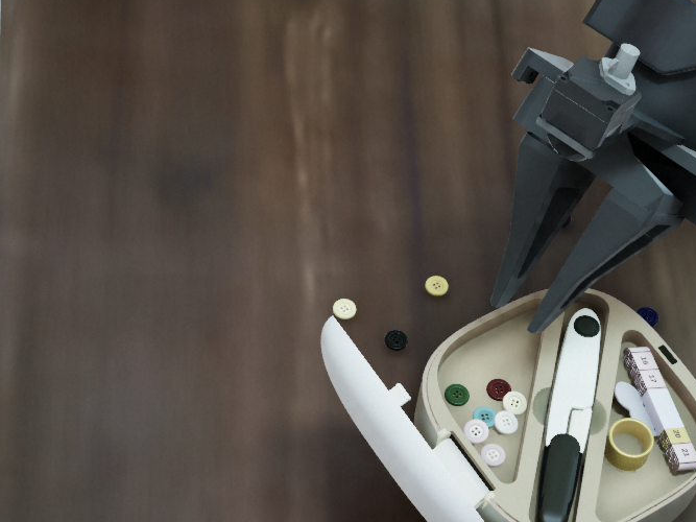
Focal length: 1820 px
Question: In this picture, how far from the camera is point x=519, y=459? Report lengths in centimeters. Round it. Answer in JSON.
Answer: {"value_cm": 79}

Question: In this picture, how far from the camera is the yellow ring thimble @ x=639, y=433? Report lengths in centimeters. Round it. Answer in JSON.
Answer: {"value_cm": 80}

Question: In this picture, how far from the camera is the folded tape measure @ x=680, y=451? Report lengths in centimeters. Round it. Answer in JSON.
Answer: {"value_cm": 80}

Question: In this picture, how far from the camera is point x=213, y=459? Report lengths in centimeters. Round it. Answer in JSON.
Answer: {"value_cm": 82}

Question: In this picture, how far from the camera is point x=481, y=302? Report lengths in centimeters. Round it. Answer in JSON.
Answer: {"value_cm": 88}

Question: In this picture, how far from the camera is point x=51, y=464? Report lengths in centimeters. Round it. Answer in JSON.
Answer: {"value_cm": 81}

